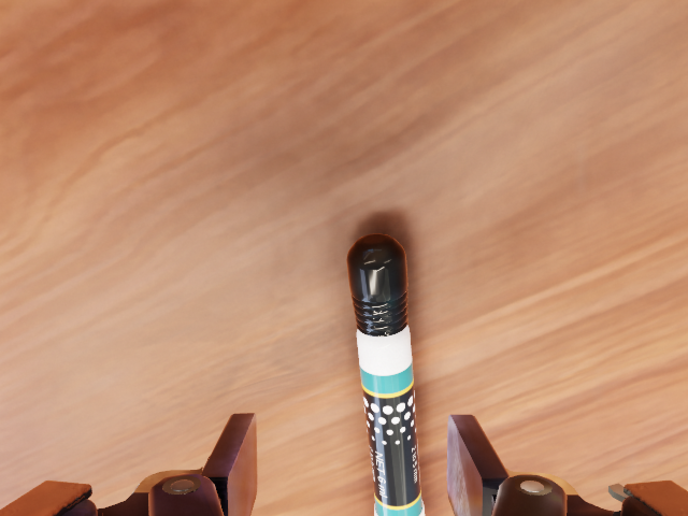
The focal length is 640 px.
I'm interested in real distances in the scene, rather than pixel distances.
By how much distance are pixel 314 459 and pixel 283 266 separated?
79 mm

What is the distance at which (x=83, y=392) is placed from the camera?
0.720 feet

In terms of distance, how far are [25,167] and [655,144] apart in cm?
18.1

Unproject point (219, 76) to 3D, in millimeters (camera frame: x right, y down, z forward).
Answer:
(-34, -49, 173)

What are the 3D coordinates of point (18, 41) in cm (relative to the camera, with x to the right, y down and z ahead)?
(-8.7, -5.8, 17.0)

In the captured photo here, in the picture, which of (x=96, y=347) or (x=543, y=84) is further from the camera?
(x=96, y=347)

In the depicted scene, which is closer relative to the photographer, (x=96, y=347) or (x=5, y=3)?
(x=5, y=3)

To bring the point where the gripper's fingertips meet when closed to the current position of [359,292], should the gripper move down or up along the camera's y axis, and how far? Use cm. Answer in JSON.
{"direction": "up", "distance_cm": 3.9}

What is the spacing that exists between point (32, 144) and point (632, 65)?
16.8 centimetres

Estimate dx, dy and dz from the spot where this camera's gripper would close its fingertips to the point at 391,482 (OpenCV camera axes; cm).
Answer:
(1.3, 2.6, 5.0)

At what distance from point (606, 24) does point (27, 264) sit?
0.18 meters

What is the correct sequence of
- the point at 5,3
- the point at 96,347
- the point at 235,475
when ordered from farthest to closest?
the point at 96,347
the point at 5,3
the point at 235,475

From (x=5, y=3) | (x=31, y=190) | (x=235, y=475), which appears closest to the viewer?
(x=235, y=475)

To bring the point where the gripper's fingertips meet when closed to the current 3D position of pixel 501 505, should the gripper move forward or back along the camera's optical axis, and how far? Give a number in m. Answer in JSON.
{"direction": "back", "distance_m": 0.055}

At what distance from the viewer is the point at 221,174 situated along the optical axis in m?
0.18

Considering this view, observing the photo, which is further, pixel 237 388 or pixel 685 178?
pixel 237 388

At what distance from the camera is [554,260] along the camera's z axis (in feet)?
0.64

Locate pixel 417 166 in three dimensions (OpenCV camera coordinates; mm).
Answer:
(21, -26, 183)

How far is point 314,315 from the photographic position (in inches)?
8.08

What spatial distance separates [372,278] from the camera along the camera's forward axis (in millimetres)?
180

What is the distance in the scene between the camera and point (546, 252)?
7.66 inches

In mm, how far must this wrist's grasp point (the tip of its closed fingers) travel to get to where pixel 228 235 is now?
74

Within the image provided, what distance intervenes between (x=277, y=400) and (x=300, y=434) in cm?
1.7

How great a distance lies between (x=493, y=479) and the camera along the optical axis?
0.12 m

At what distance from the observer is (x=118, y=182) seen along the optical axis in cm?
18.6

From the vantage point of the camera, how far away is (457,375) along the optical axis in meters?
0.21

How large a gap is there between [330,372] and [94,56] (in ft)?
0.39
